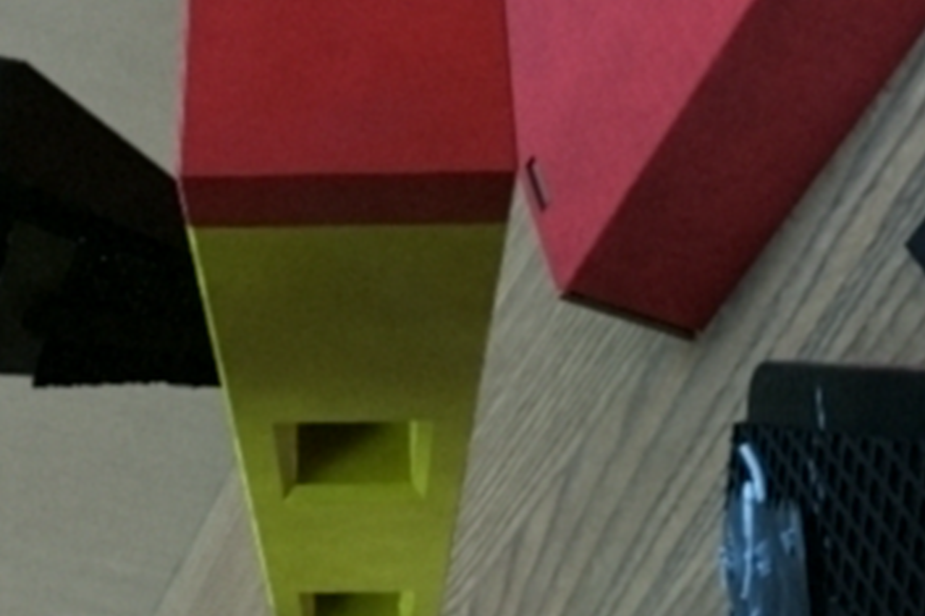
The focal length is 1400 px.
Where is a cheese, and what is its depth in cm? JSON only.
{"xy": [344, 58], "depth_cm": 8.5}
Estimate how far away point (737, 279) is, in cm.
36.1
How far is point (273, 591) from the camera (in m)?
0.158
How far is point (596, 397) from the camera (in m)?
0.416
